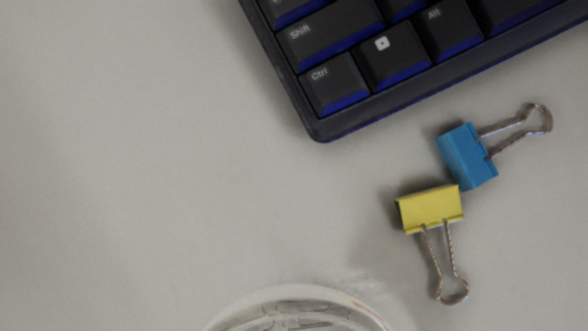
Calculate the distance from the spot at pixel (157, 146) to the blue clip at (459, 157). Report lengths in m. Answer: 0.127
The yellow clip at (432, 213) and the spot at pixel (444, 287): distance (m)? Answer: 0.032
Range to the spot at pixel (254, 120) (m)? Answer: 0.270
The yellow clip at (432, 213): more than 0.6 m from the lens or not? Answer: no
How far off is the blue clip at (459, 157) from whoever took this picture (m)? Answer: 0.256
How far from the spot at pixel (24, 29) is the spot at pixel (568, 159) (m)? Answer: 0.242
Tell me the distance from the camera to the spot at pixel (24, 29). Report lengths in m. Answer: 0.273
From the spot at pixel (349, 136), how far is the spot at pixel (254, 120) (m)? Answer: 0.041
